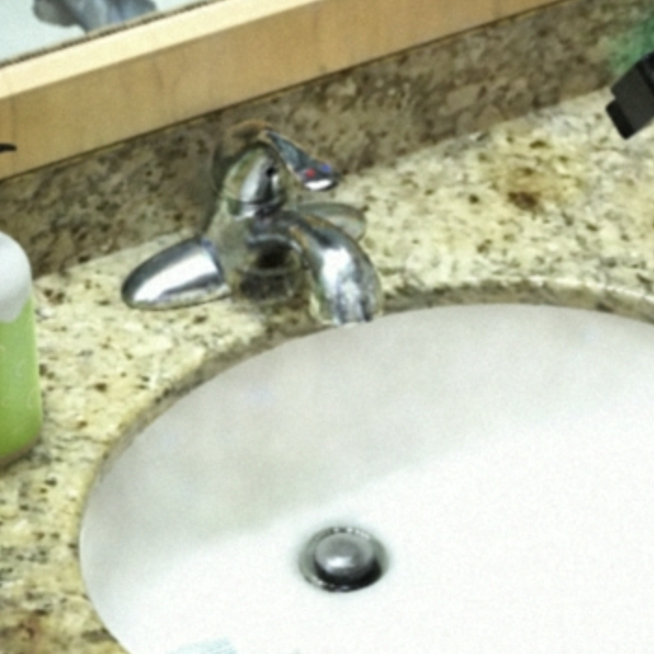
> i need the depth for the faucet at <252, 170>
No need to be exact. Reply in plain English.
I'd estimate 1.7 m.
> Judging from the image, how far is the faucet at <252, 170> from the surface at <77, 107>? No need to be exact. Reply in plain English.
My estimate is 0.1 m.
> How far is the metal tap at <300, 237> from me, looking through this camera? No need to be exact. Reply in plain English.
I'd say 1.7 m.
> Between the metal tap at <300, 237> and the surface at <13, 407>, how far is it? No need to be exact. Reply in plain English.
Roughly 0.2 m.
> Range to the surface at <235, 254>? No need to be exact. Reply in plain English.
About 1.7 m from the camera.
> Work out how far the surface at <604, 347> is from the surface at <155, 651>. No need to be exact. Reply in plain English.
0.3 m or so.
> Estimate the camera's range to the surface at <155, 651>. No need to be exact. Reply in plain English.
It's about 1.7 m away.
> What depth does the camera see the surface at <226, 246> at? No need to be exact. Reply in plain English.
1.7 m from the camera.
